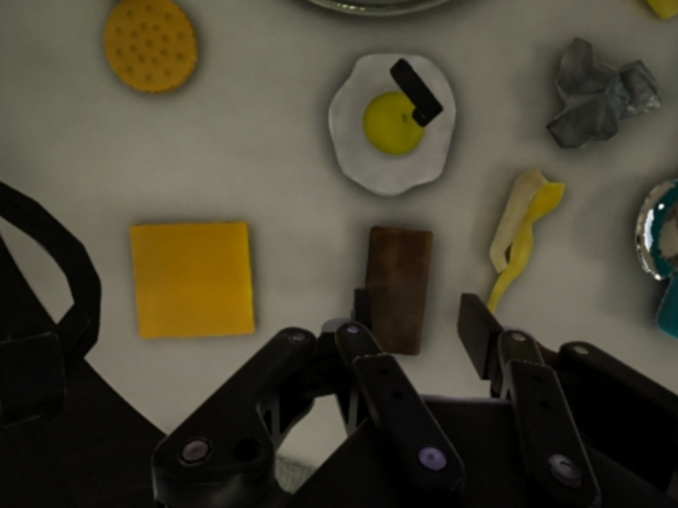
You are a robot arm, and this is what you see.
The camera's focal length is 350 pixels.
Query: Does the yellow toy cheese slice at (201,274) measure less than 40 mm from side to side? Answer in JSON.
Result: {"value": false}
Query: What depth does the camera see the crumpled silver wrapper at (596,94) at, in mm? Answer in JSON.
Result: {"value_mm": 158}
